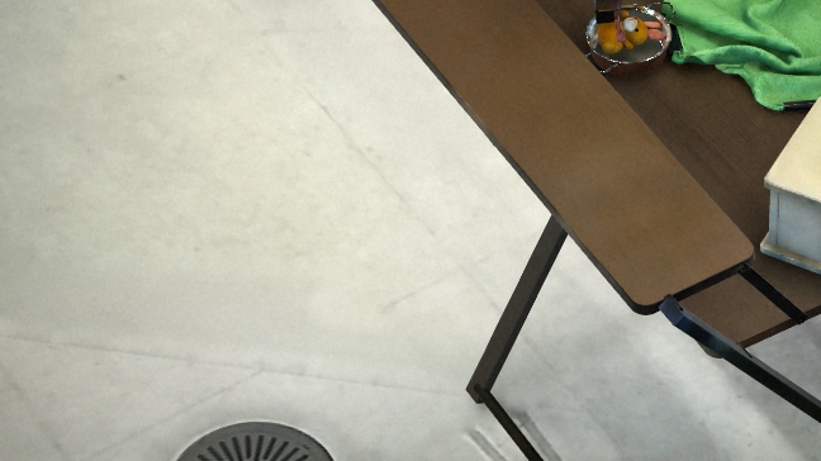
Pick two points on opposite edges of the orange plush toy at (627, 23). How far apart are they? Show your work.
Real size: about 4.3 cm
Edge pixels: (623, 10), (634, 45)
Size in the image = sqrt((634 - 623)^2 + (45 - 10)^2) = 37 px
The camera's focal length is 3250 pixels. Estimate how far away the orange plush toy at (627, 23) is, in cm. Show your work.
Distance from the camera = focal length * real size / size in the image = 3250 * 4.3 / 37 = 377.7 cm
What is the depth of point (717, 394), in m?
4.353
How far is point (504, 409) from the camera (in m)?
4.346
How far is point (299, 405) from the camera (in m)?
4.362
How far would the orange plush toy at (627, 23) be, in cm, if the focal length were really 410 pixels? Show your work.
Distance from the camera = focal length * real size / size in the image = 410 * 4.3 / 37 = 47.6 cm
